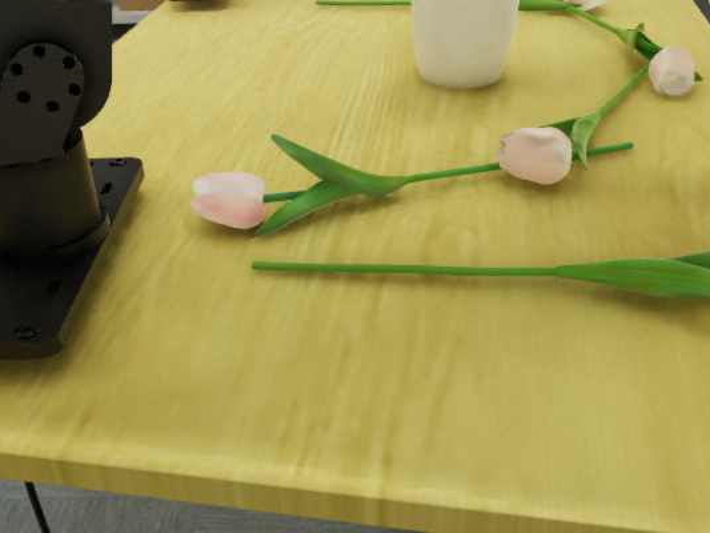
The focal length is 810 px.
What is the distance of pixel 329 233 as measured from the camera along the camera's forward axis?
499 mm

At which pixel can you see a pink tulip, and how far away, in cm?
(696,276), 40.7 cm

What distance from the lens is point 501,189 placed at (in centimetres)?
54.2

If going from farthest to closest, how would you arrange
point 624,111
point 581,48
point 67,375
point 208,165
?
point 581,48 → point 624,111 → point 208,165 → point 67,375

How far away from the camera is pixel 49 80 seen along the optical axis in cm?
37.9

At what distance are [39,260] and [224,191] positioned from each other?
0.114 meters

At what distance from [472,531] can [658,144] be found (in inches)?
14.77

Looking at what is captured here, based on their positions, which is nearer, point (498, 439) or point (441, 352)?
point (498, 439)

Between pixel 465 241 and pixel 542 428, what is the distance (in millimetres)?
158

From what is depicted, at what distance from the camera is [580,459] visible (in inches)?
13.47

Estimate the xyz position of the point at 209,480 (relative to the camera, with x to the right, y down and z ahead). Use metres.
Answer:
(-0.061, 0.090, 0.338)

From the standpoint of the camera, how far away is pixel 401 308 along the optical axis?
43.3cm

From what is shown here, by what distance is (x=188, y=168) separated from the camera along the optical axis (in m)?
0.579

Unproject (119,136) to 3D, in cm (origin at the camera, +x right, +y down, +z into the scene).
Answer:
(-18.5, -10.2, 62.8)

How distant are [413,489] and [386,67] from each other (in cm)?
49.8

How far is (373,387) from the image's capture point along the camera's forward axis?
38.2 cm

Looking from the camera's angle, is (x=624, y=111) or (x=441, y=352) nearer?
(x=441, y=352)

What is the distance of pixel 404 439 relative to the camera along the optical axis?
0.353 meters
